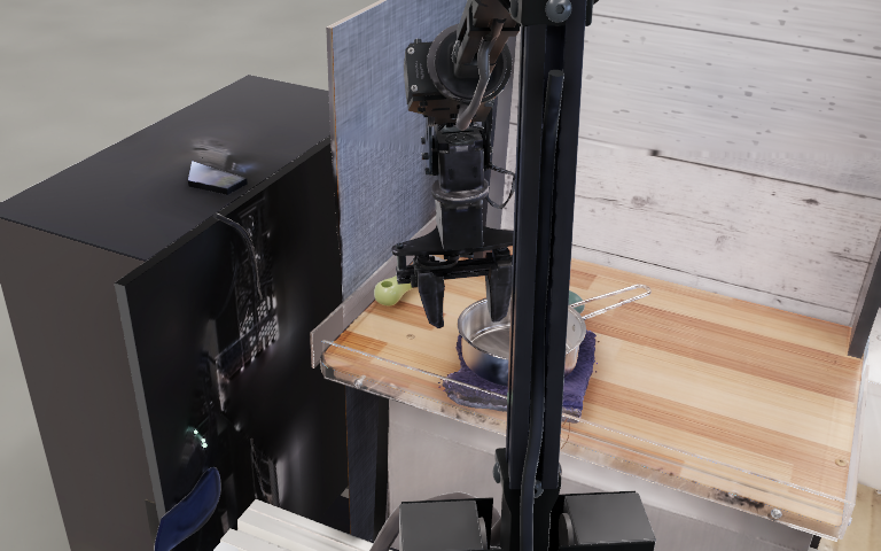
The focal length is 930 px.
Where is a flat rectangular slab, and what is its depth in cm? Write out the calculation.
Position in the image: (200, 176)
Opposite edges: (189, 173), (243, 187)
Apparent size = sqrt((243 - 189)**2 + (187 - 173)**2) = 56 px
Real size ~ 6.0 cm
Distance = focal length * real size / apparent size = 930 * 6.0 / 56 = 99.6 cm
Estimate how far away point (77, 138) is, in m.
2.356
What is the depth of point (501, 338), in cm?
74.6
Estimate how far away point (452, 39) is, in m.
0.529
